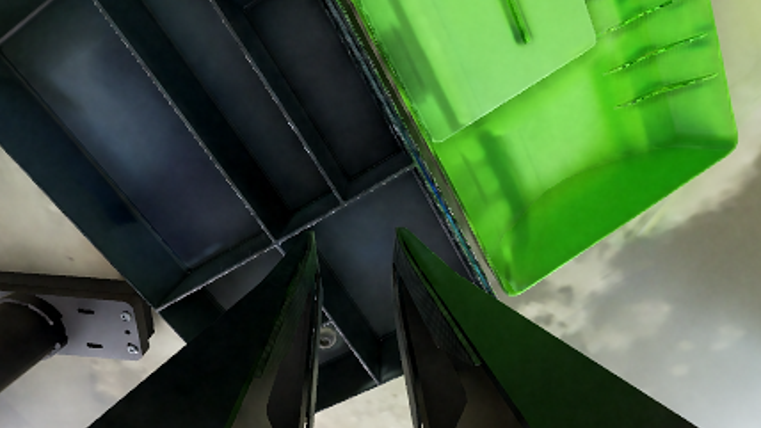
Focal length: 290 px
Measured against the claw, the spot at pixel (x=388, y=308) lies right.
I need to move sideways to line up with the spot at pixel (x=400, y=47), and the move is 4 cm to the right.
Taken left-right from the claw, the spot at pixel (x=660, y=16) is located 22 cm to the right.
